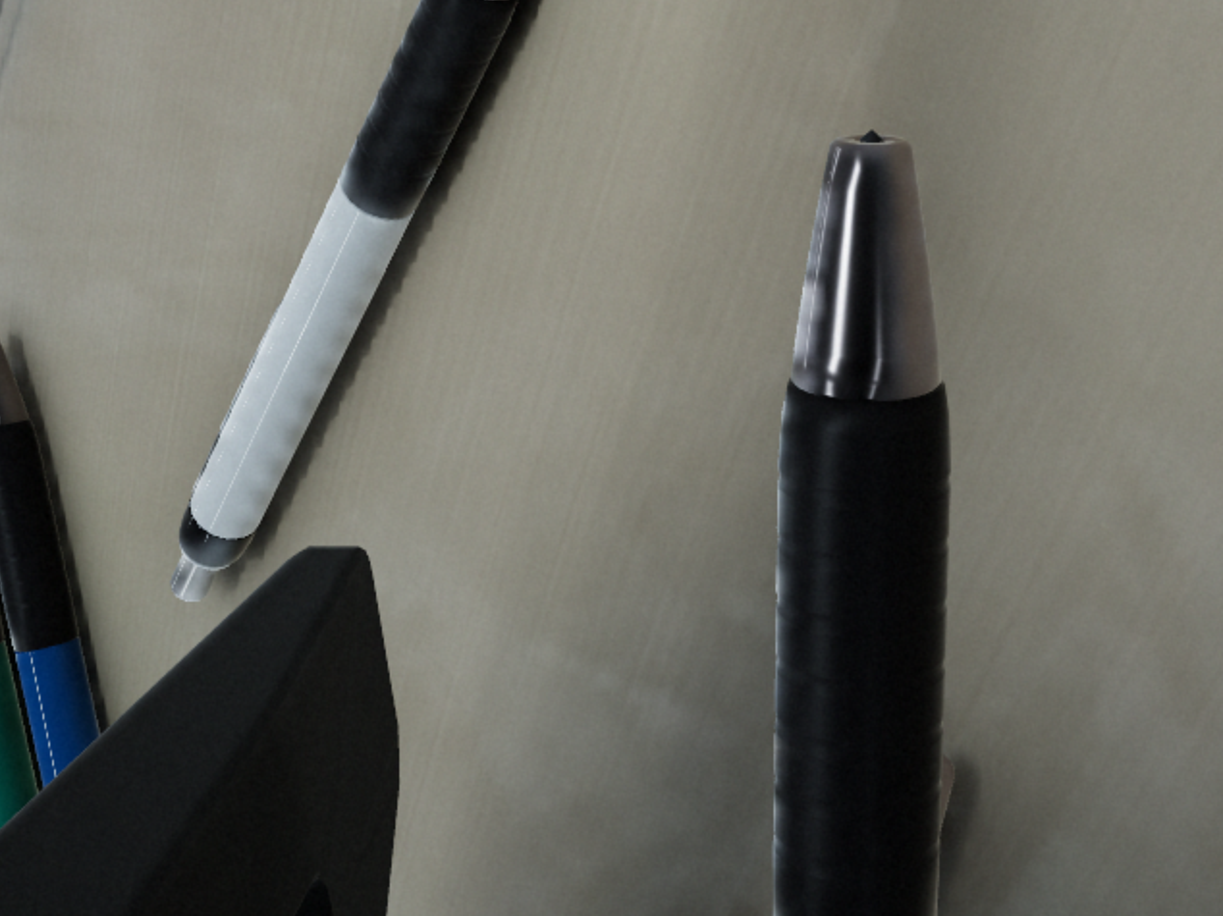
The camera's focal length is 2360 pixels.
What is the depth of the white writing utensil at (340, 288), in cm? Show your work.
True size ≈ 1.0 cm
Opposite edges: (298, 268), (368, 302)
Apparent size = √((368 - 298)² + (302 - 268)²) = 78 px
Depth = focal length · true size / apparent size = 2360 · 1.0 / 78 = 30.3 cm
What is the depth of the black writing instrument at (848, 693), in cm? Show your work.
True size ≈ 1.1 cm
Opposite edges: (775, 692), (944, 695)
Apparent size = √((944 - 775)² + (695 - 692)²) = 169 px
Depth = focal length · true size / apparent size = 2360 · 1.1 / 169 = 15.4 cm
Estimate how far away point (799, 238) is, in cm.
26.3
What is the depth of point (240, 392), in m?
0.344
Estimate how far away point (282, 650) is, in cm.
9.3
